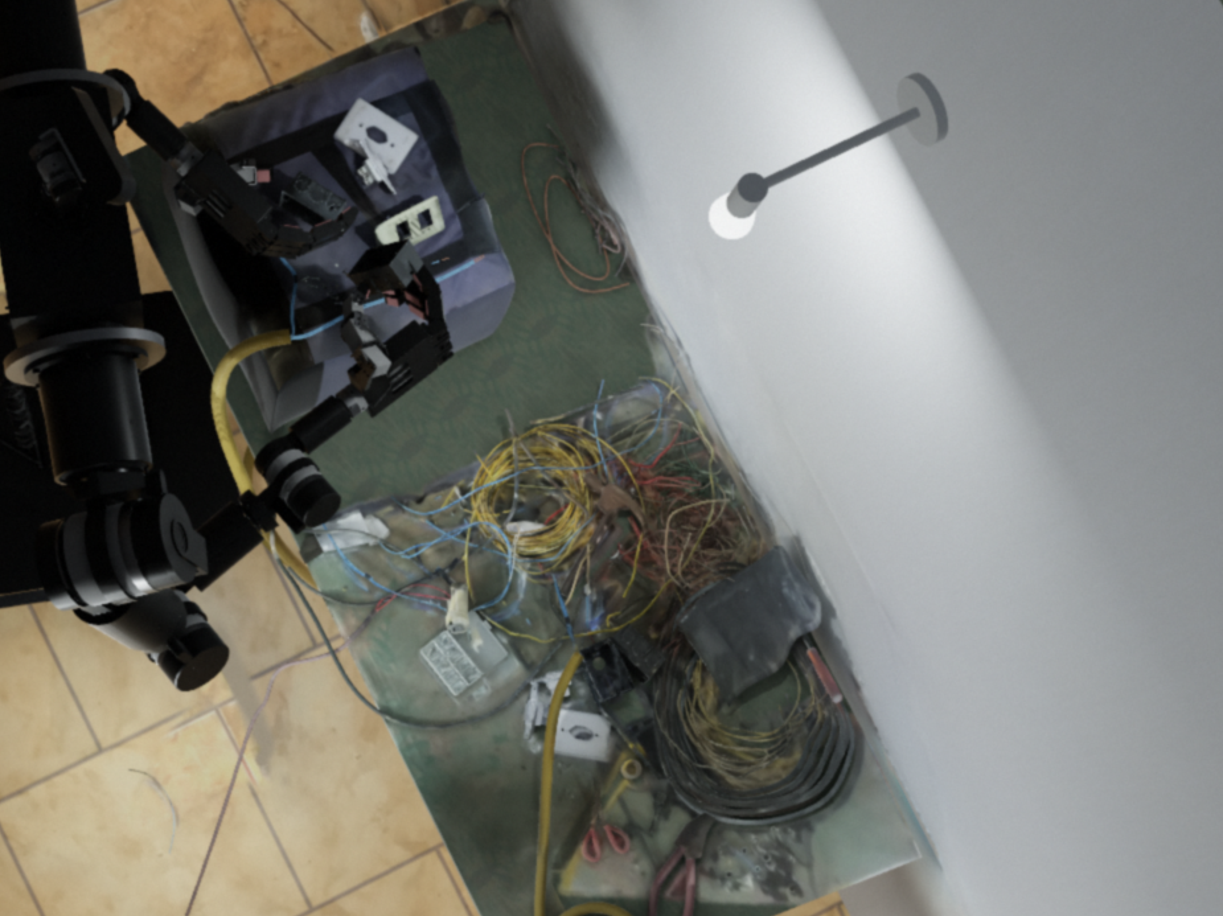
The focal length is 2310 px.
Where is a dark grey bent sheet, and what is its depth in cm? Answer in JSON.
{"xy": [764, 606], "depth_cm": 400.9}
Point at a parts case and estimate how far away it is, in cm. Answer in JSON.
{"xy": [448, 664], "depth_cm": 402.9}
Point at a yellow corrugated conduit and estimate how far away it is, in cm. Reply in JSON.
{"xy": [217, 409], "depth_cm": 379.0}
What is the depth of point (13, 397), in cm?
400.2
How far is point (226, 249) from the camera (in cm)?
373.8
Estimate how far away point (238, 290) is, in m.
3.741
